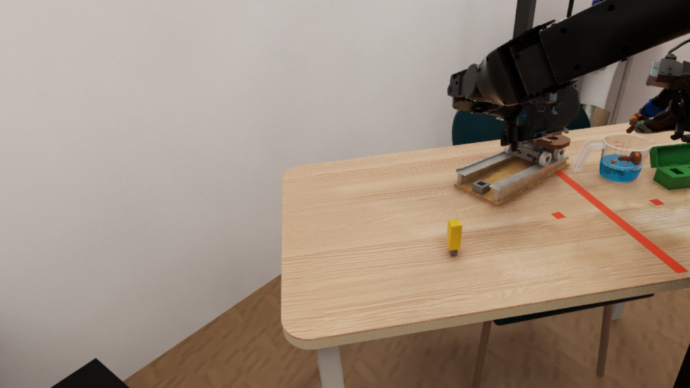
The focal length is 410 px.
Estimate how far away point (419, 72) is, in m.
2.146
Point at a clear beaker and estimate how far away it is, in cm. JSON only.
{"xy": [620, 166], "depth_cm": 87.4}
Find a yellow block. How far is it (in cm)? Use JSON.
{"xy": [453, 250], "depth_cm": 72.1}
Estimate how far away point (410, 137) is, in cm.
227.8
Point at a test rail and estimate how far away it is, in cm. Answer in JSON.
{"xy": [496, 183], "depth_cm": 86.2}
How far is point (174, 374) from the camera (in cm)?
144.5
